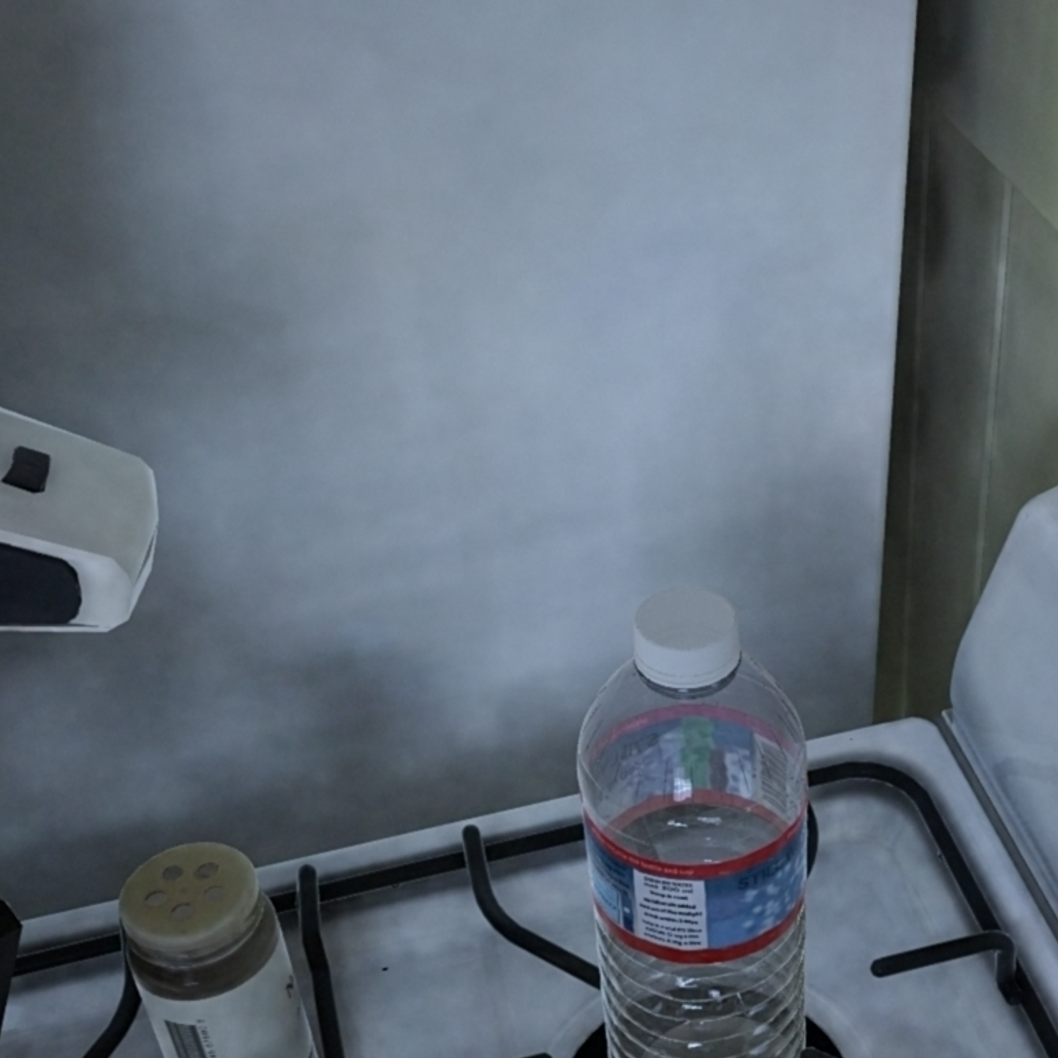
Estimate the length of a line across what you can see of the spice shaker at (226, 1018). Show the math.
Physical size ~ 4.4 cm
Opposite edges: (159, 1043), (298, 993)
Size in the image = sqrt((298 - 159)**2 + (1043 - 993)**2) = 148 px
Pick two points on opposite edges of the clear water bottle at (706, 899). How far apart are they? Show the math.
Physical size ~ 6.1 cm
Opposite edges: (593, 905), (805, 895)
Size in the image = sqrt((805 - 593)**2 + (905 - 895)**2) = 212 px
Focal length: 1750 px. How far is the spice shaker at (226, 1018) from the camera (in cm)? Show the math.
Distance from the camera = focal length * physical size / size in the image = 1750 * 4.4 / 148 = 52.0 cm
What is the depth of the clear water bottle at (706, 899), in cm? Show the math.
Distance from the camera = focal length * physical size / size in the image = 1750 * 6.1 / 212 = 50.4 cm
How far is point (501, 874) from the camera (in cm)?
65.0
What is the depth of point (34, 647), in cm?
60.4
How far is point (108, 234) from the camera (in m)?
0.52
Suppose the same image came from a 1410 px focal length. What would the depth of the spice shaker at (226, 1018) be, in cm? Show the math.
Distance from the camera = focal length * physical size / size in the image = 1410 * 4.4 / 148 = 41.9 cm
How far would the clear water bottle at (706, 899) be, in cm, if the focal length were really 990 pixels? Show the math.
Distance from the camera = focal length * physical size / size in the image = 990 * 6.1 / 212 = 28.5 cm
